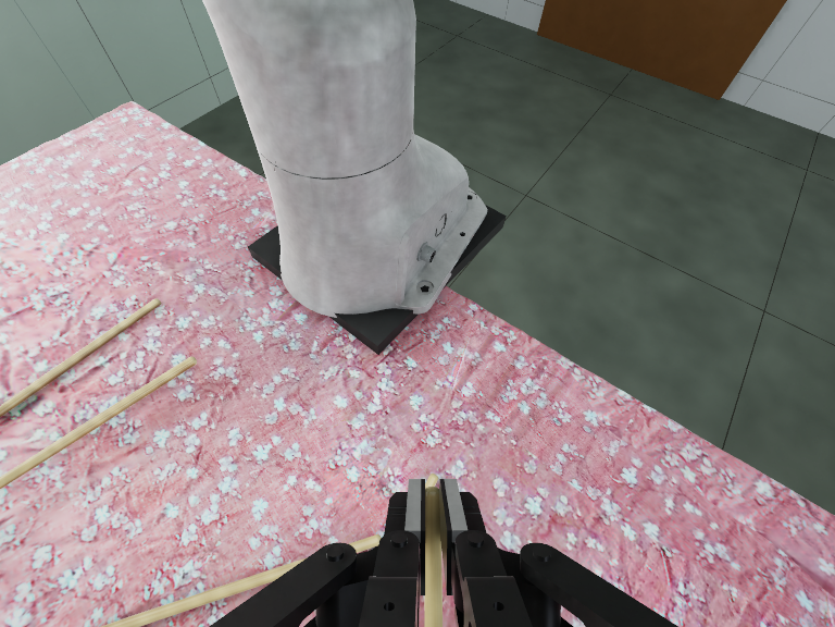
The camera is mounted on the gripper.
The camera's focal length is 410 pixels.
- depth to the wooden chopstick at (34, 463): 28.9 cm
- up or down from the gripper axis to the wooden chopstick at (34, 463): down
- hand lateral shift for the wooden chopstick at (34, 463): 27.4 cm to the left
